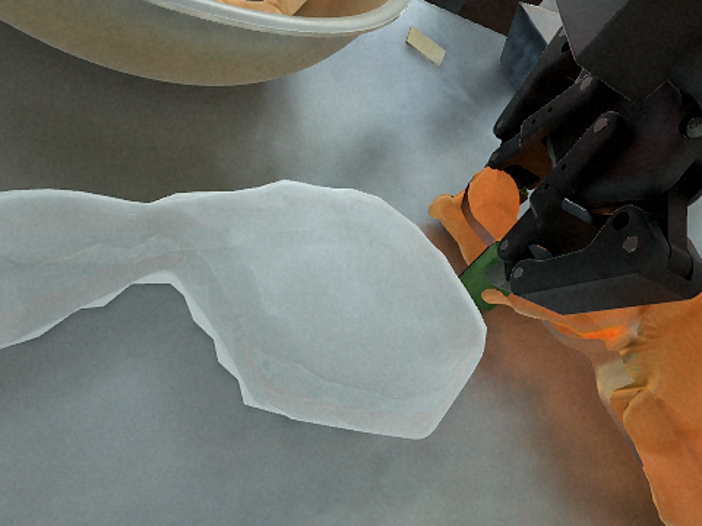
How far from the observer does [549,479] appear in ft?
0.63

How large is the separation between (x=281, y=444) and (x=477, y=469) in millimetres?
81

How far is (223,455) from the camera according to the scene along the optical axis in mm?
144

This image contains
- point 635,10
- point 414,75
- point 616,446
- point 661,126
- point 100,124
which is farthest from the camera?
point 414,75

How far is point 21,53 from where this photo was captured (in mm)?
186

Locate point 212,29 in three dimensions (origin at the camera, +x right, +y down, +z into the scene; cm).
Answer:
(-4.2, -7.3, 14.6)

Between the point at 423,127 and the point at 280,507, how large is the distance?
0.740ft

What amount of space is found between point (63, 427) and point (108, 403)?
0.01m

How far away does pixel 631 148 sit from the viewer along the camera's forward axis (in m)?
0.14

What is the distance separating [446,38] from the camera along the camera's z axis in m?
0.37

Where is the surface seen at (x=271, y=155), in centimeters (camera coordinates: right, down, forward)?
(-3.6, -5.0, 21.6)

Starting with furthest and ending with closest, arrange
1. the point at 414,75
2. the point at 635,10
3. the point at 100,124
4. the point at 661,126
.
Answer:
1. the point at 414,75
2. the point at 100,124
3. the point at 661,126
4. the point at 635,10

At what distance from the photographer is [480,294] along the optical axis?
21.3cm

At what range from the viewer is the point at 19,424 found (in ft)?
0.42

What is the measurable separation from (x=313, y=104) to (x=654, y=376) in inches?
8.36

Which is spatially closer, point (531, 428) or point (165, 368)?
point (165, 368)

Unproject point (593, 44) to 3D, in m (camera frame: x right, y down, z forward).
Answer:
(0.065, -0.059, 0.117)

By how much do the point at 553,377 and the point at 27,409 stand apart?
0.697 feet

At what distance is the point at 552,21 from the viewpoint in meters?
0.39

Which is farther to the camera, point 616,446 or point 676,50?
point 616,446

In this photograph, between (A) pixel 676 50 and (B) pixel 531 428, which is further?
(B) pixel 531 428

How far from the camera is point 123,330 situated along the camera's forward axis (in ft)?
0.49

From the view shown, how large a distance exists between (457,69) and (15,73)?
27.8 centimetres
